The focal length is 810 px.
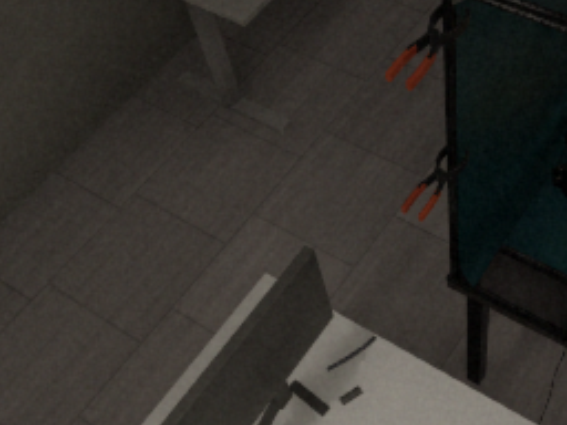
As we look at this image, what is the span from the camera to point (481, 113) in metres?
1.704

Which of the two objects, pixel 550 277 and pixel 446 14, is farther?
pixel 550 277

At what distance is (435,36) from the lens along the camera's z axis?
1.360 metres

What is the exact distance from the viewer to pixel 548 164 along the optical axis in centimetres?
227.9

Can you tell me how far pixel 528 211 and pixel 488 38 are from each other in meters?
0.809

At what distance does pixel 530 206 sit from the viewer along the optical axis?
2.231 metres

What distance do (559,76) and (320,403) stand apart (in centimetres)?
106.1

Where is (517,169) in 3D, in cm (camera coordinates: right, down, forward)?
(63.0, -11.8, 212.6)

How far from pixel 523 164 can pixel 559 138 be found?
225 mm

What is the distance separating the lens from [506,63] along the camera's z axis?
169.3cm

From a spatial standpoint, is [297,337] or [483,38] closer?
[483,38]

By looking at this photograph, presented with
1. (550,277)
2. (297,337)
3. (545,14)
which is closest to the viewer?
(545,14)

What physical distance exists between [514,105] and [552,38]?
0.192m

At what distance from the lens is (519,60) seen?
5.768 ft

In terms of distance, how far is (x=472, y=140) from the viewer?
1.731 metres

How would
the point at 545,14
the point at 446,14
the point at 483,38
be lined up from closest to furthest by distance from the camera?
the point at 545,14 → the point at 446,14 → the point at 483,38

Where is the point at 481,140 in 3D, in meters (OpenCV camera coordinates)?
(0.444, -0.163, 1.780)

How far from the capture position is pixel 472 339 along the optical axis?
2.448 metres

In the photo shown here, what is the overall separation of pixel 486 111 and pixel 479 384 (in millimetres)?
1293

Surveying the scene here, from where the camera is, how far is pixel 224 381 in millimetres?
1658

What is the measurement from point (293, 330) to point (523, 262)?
27.94 inches

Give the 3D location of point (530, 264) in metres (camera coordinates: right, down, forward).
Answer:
(0.664, 0.140, 2.112)
